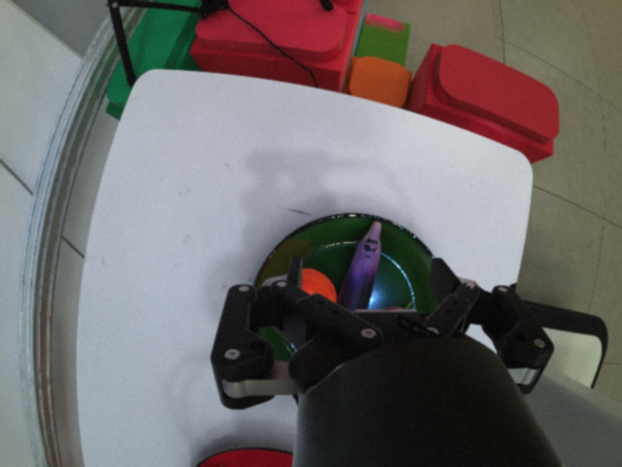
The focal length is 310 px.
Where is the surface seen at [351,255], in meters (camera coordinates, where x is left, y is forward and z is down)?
(-0.046, 0.347, 0.025)

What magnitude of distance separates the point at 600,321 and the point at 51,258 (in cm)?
143.7

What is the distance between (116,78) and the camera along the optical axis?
1.531 ft

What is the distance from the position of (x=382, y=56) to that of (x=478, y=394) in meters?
0.94

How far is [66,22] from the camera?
0.37 metres

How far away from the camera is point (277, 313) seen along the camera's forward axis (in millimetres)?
150

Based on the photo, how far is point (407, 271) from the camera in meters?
0.34

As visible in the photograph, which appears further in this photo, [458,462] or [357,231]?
[357,231]

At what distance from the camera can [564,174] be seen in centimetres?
87.6

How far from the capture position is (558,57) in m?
0.89

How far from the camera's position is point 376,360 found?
73 millimetres

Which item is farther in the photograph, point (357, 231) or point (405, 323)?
point (357, 231)

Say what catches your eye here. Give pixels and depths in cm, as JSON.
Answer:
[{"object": "stand", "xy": [206, 4], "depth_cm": 42.9}, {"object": "purple eggplant", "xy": [366, 257], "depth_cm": 31.0}]

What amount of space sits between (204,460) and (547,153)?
792 mm

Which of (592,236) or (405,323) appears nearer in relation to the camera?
(405,323)

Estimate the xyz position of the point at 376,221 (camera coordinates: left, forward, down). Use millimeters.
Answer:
(-69, 317, -13)

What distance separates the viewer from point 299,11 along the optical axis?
45.7 centimetres

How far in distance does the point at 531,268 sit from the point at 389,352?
109.4cm
